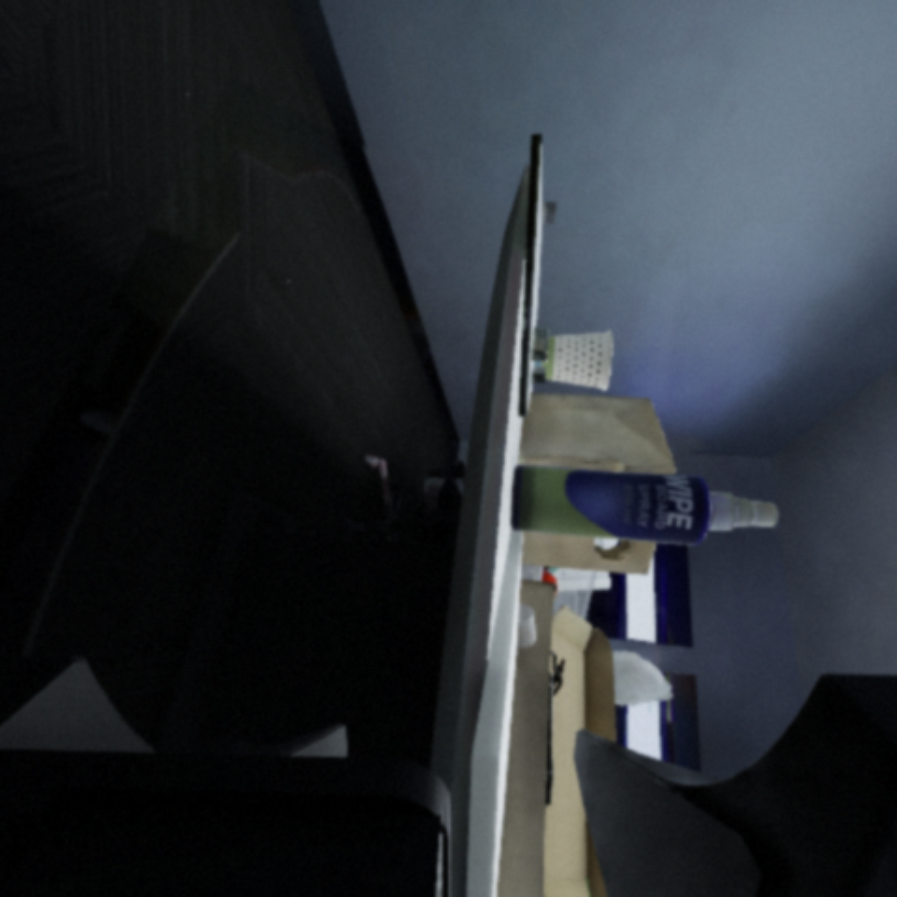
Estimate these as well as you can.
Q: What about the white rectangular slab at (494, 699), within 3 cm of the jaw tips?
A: No
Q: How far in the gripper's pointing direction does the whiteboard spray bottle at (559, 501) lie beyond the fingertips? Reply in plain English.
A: Along where the gripper points, the separation between its tips and the whiteboard spray bottle at (559, 501) is 19.9 cm.
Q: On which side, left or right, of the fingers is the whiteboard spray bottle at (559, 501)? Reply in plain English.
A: In this image, the whiteboard spray bottle at (559, 501) sits on the gripper's right.
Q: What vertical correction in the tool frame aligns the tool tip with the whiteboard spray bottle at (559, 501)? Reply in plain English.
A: The TCP, moving up or down in the tool frame to center on the whiteboard spray bottle at (559, 501), needs to go 1.4 cm down.
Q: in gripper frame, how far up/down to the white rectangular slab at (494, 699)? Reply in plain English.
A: The gripper's vertical error to the white rectangular slab at (494, 699), expressed in its own frame, is 2.4 cm down.
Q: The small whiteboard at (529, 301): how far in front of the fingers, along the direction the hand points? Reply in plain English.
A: The gripper's remaining advance to be level with the small whiteboard at (529, 301) is 26.3 cm.
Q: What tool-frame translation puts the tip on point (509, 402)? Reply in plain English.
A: The fingertips will meet point (509, 402) after a gripper-frame move of 2.3 cm right, 6.9 cm up and 15.1 cm forward.
